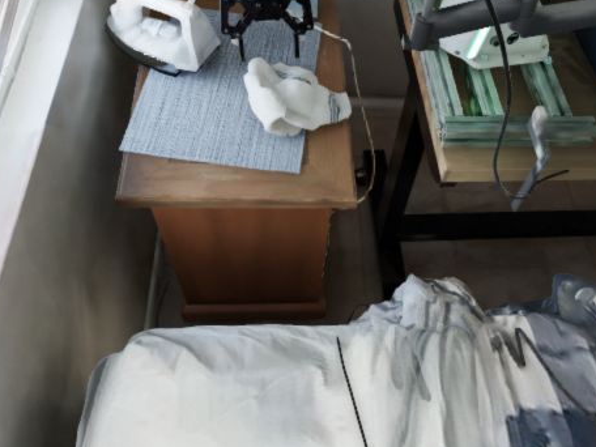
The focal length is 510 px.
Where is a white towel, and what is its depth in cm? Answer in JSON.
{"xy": [296, 105], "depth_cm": 94.9}
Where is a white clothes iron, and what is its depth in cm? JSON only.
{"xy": [164, 38], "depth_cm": 100.6}
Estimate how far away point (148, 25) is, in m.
1.006
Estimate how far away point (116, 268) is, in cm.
113.3
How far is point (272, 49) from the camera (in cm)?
110.1
